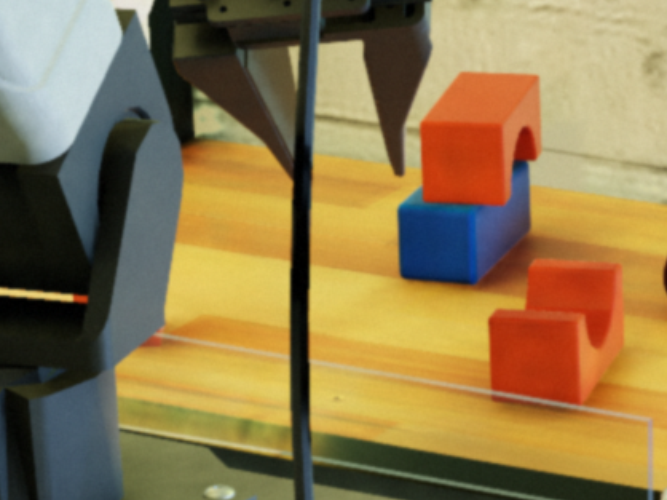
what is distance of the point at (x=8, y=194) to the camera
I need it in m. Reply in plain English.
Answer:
About 1.28 m from the camera.
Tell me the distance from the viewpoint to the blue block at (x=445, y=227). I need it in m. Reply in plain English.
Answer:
Estimated at 1.69 m.
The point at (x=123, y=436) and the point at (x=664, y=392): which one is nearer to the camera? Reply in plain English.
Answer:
Pretty sure it's the point at (x=123, y=436).
